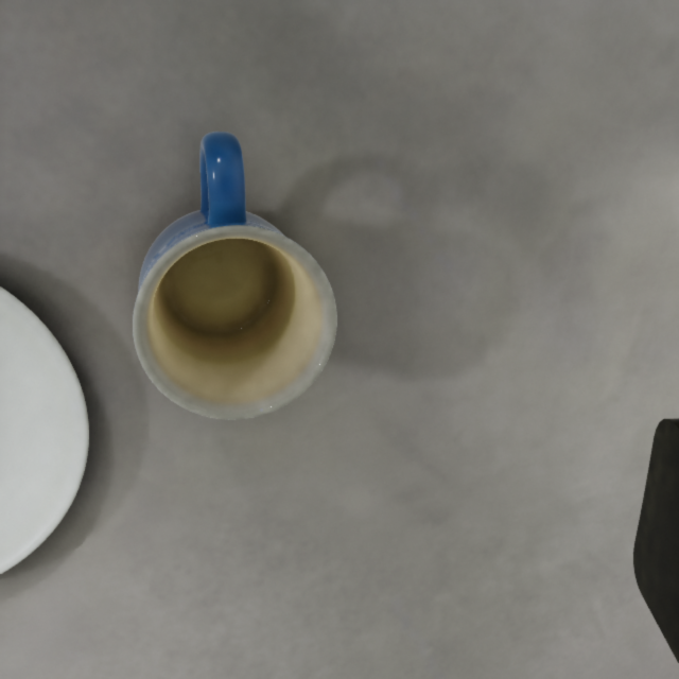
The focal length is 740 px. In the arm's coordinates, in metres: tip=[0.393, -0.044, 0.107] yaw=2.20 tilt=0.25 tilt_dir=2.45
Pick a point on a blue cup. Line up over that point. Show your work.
Blue cup: at (195, 317)
Spot straight below the gripper: (198, 238)
Gap right in the picture ≈ 0.001 m
Gap up in the picture ≈ -0.041 m
Picture right, in the arm's axes = (cos(yaw), sin(yaw)) = (cos(2.20), sin(2.20)) = (-0.589, 0.808)
Picture up, in the arm's axes = (-sin(yaw), cos(yaw)) = (-0.808, -0.589)
Move = gap right · picture right + gap up · picture up = 0.001 · (-0.589, 0.808) + (-0.041) · (-0.808, -0.589) = (0.033, 0.025) m
Target = tip + move = (0.393, -0.044) + (0.033, 0.025) = (0.426, -0.019) m
Distance to move = √(0.033² + 0.025²) = 0.041 m
Lined up before the move (within 0.02 m)? 0.041 ≥ 0.02, so no
